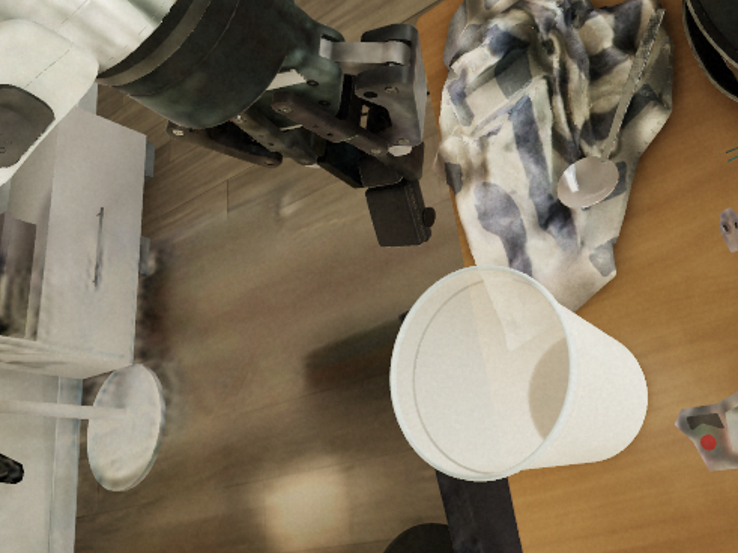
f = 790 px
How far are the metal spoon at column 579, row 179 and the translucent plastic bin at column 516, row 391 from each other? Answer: 0.152m
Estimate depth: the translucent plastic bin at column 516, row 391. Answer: 0.544m
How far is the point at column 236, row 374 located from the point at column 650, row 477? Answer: 1.785m
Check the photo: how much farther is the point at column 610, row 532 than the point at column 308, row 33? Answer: 0.195m
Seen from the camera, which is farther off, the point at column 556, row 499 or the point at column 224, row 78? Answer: the point at column 556, row 499
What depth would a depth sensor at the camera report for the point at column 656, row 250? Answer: 0.516m
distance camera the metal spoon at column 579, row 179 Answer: 0.540m
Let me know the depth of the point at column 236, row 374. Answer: 2.183m
